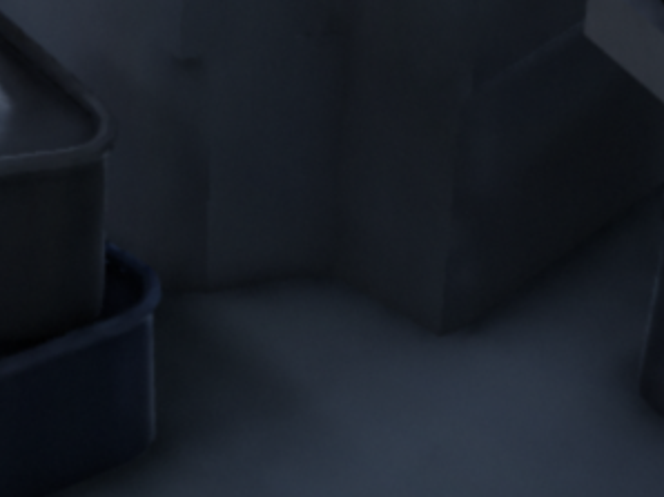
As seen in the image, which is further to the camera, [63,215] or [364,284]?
[364,284]

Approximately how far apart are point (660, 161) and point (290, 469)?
234 mm

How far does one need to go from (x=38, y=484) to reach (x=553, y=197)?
0.788ft

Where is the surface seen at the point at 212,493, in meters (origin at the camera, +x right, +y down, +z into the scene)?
(-0.043, 0.089, 0.913)

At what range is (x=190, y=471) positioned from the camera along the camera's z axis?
92.2 centimetres

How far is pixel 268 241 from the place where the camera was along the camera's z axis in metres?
0.99

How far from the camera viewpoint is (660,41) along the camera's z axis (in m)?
0.40

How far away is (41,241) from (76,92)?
5.3cm

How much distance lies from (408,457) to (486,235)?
96mm

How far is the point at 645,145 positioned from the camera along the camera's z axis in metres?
1.04

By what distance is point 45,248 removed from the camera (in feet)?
2.79

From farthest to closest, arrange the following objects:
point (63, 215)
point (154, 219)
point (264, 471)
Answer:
1. point (154, 219)
2. point (264, 471)
3. point (63, 215)

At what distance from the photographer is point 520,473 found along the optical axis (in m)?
0.93

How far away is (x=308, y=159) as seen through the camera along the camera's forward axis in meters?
0.97

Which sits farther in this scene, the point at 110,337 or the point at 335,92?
the point at 335,92

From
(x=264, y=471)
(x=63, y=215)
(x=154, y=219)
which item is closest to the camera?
(x=63, y=215)

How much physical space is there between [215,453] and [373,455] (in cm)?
5.8

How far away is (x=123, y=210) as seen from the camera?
1003 millimetres

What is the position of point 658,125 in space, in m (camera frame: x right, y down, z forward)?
(0.134, -0.051, 1.040)

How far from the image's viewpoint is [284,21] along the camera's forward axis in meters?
0.93

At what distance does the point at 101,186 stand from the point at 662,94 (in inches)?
18.24

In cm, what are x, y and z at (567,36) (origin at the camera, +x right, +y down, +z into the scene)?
(8.8, -8.0, 94.7)

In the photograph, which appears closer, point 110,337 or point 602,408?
point 110,337
